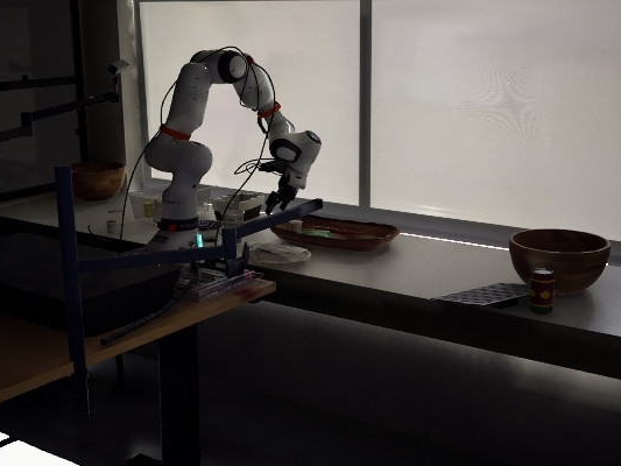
I'd like the distance from the camera to point <459, 251>. I need it in feet. Number only. -> 10.3
I'd like the distance from the camera to the red can located at <537, 280>. I need it in feet. Number only. -> 8.1
I'd like the distance from the camera to the large wooden bowl located at <574, 255>. I need it in feet. Number only. -> 8.4
I'd like the distance from the camera to the checkered board located at <498, 294>. I need it in feet. Number only. -> 8.4
I'd like the distance from the camera to point <416, 354>. I need it in feet. Number only. -> 11.4
